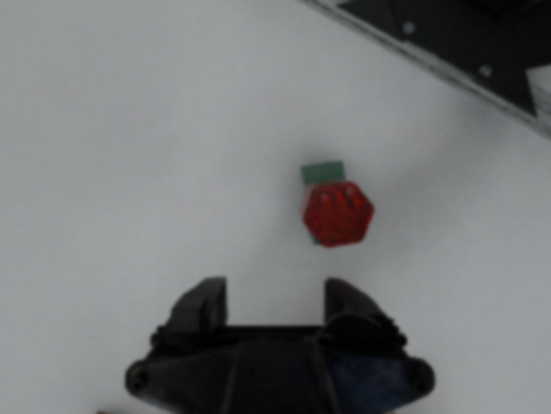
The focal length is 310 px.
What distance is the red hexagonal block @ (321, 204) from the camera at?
roughly 18.6 cm
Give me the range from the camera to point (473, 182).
roughly 25.6 cm
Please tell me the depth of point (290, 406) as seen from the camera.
roughly 7.7 cm
